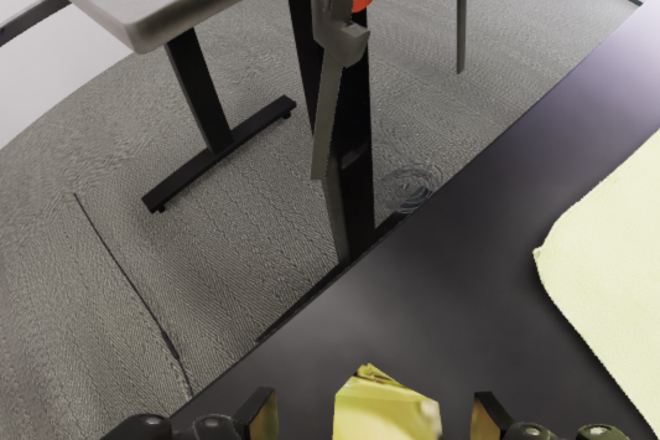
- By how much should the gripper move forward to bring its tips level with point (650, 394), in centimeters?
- about 3.0 cm
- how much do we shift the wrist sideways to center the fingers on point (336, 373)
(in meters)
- 0.020 m left
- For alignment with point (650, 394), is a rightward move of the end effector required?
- yes
